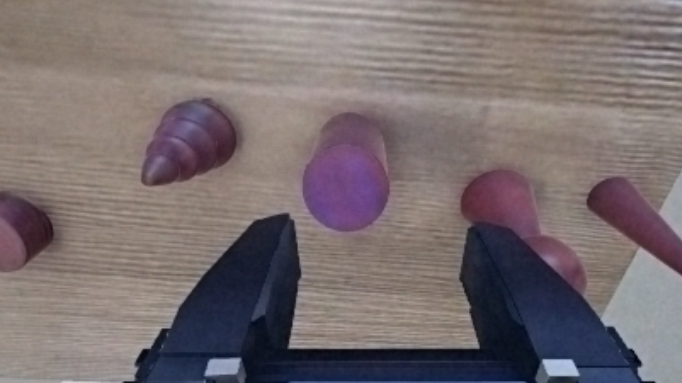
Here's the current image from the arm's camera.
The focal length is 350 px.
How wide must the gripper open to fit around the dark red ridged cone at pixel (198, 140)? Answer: Around 0.040 meters.
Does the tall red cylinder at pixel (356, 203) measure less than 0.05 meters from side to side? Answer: Yes.
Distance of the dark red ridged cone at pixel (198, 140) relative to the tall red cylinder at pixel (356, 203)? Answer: Around 0.072 meters.
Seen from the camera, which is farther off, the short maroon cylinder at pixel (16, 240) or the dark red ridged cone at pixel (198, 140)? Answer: The short maroon cylinder.
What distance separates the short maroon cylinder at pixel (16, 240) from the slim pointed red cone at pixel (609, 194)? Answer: Around 0.305 meters.
